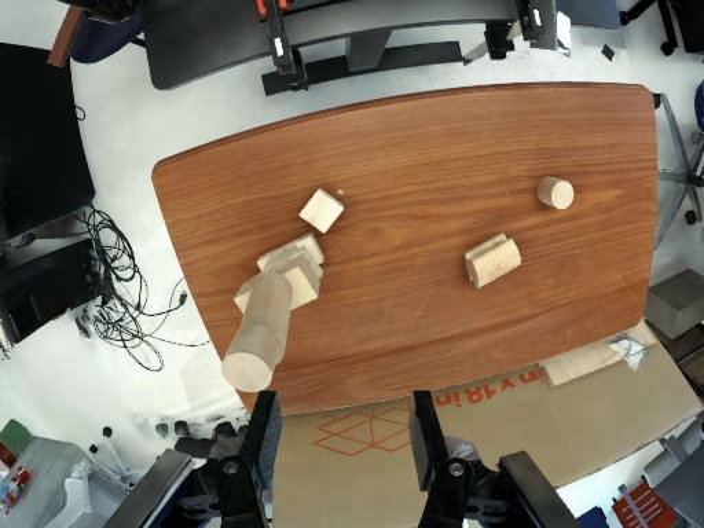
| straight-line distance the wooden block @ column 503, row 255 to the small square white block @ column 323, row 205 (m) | 0.178 |
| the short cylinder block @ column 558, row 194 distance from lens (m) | 0.286 |
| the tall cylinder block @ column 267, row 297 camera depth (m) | 0.221 |
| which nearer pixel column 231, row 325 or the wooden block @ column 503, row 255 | wooden block @ column 503, row 255 |
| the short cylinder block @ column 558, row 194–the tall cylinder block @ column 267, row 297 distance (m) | 0.280 |
